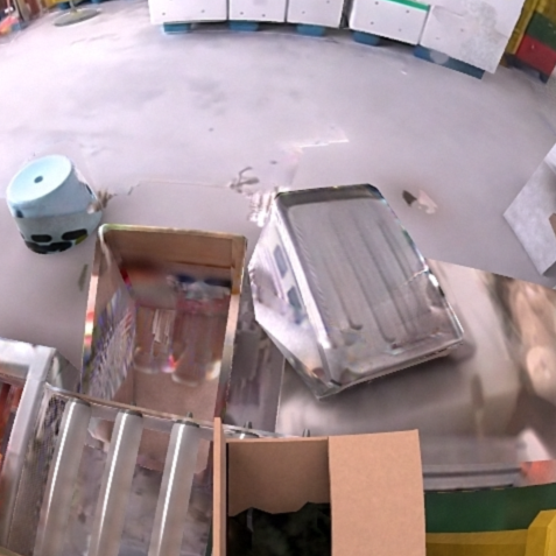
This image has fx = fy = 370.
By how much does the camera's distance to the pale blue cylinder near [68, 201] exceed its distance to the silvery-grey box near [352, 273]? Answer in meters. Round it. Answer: 0.39 m
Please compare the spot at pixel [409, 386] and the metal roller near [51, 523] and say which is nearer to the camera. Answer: the metal roller near [51, 523]
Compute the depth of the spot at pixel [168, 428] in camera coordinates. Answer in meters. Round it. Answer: 0.34 m
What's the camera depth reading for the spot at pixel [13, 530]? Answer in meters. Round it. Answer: 0.21 m
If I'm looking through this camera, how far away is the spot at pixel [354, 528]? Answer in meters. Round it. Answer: 0.15 m
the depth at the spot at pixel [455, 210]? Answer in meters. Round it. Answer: 1.35 m
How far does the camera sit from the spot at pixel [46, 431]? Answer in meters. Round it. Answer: 0.29 m
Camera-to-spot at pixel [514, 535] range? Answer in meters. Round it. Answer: 0.20 m
